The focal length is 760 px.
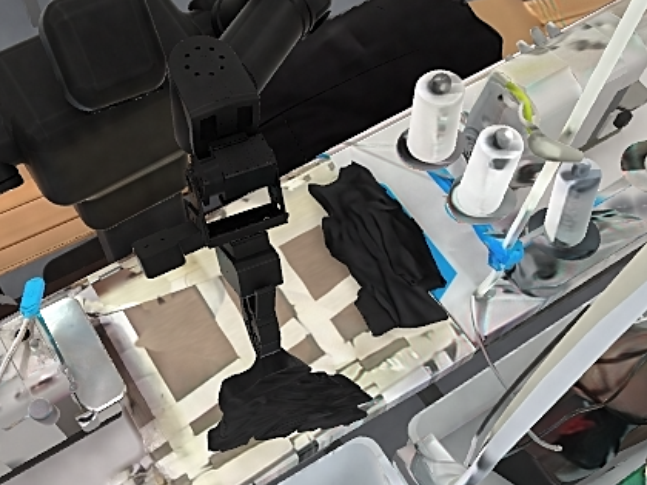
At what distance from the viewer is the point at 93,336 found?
4.197 ft

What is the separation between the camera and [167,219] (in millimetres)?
1559

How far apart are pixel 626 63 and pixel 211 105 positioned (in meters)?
0.986

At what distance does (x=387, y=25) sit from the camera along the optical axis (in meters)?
2.049

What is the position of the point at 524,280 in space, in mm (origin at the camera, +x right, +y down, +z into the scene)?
(384, 77, 1479)

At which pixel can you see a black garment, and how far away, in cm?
(253, 407), 99.7 cm

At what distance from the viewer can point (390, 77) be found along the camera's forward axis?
196.1 cm

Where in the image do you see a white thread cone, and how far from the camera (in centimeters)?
(429, 143), 133.9 centimeters

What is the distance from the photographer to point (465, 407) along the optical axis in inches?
62.82

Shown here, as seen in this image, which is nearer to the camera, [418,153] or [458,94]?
[458,94]

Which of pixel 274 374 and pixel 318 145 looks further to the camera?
pixel 318 145

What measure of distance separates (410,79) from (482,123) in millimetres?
510

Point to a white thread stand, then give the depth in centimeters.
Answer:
[550, 151], 105.1 centimeters

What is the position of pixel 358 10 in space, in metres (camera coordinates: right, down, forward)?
(0.089, -0.614, 2.131)

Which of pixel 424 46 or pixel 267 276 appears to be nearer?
pixel 267 276

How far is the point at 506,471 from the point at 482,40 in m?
1.108

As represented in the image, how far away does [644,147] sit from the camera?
145.9 cm

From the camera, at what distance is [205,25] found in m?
1.264

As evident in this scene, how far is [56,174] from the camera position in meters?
1.198

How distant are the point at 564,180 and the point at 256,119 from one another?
0.600m
